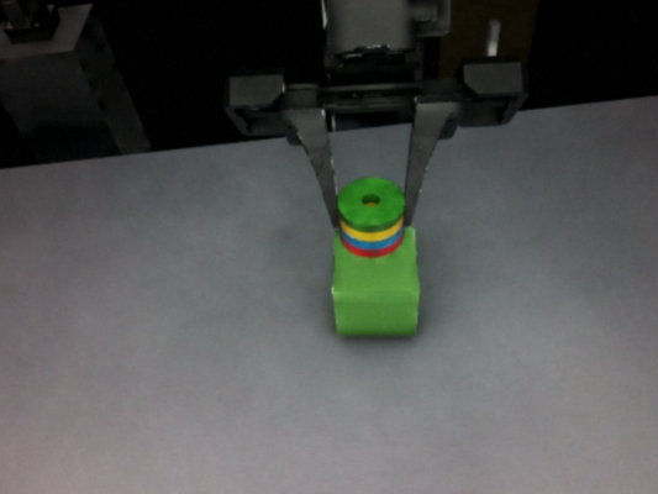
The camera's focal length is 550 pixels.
> In this picture, how far from the camera is point (293, 199)? Report lengths in m. Round it.
Around 0.54 metres.
> How far from the camera would you say point (68, 343) is? Report lengths in m. Round it.
Around 0.45 metres.
> Point (284, 339) is how far from the camera? Report lengths in m. Round it.
Around 0.44 metres.
> What's the depth to point (626, 383)? Report lengths in m. Round it.
Around 0.40 metres.
> How far away does point (421, 392) sit from the point where this was shot? Report lengths in m. Round it.
Around 0.40 metres.
> Tell me how far into the scene point (467, 400) sits, measured from the camera. Report lengths in m. Round it.
Around 0.40 metres.
> How far is point (103, 358) from where the picture was taken? Report lengths in m. Round it.
Around 0.44 metres.
> Straight-line distance, point (284, 339) to point (68, 343)? Report lengths in m. Round it.
Around 0.18 metres.
